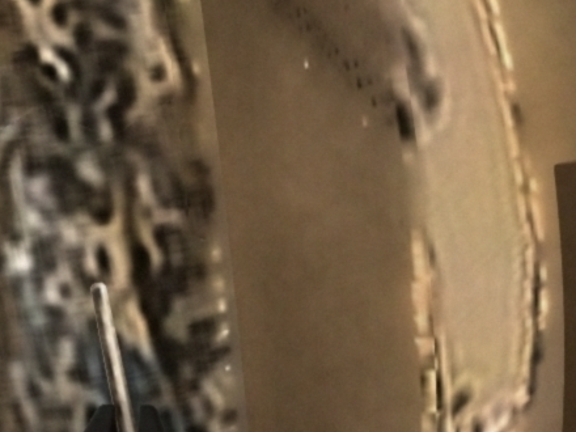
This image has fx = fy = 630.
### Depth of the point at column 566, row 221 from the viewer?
9.4 cm

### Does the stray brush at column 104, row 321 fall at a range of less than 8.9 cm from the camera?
No

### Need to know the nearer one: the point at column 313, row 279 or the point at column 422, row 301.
The point at column 422, row 301

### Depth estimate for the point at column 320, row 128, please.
10.2 cm

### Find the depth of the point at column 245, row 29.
12.3 cm

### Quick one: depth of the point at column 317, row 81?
10.1 cm

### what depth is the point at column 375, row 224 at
9.2 cm

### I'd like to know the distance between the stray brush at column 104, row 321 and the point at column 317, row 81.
6.9 cm

